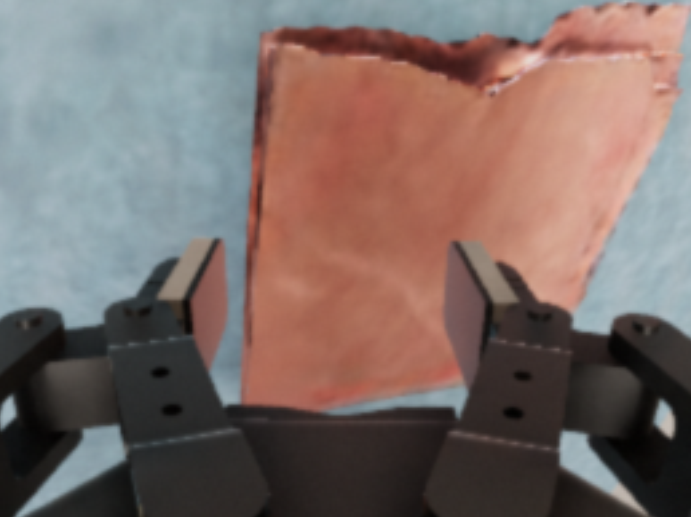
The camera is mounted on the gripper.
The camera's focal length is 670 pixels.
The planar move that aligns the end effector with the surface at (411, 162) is 0.024 m to the right and 0.015 m up.
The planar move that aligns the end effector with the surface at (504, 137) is 0.056 m to the right and 0.022 m up.
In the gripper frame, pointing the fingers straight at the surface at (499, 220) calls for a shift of 0.061 m to the right and 0.012 m down.
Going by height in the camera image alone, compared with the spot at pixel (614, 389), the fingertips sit higher.
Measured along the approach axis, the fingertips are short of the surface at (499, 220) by 0.087 m.
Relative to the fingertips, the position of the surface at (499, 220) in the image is higher.
